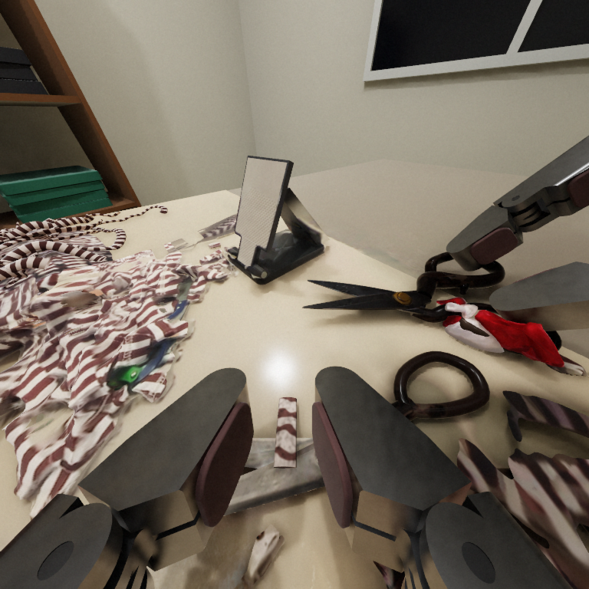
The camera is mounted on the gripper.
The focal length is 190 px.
Determine whether the black folding stand at 269,256 is positioned at a distance of less than 0.15 metres from the camera.
Nope.
Who is nearer to the camera, the striped fabric at 229,222 or the spot at 104,324? Reply in plain English.
the spot at 104,324
Along the viewing direction, how far away is the spot at 428,287? Reply in plain English.
The spot at 428,287 sits about 0.181 metres away.
How far off is the spot at 366,249 from whoever took this picture? Reply in plain English.
Looks like 0.276 metres.
How far are the black folding stand at 269,256 and the striped fabric at 229,222 from each other? Reply in plain English.
~0.154 metres
What depth does the camera see the spot at 475,343 at? Reply in plain English.
Looks like 0.152 metres.
depth of the spot at 102,160
Reply in plain English.
Depth: 1.042 metres.
Give me the depth of the spot at 529,471. Reply in plain English.
It's 0.092 metres away.
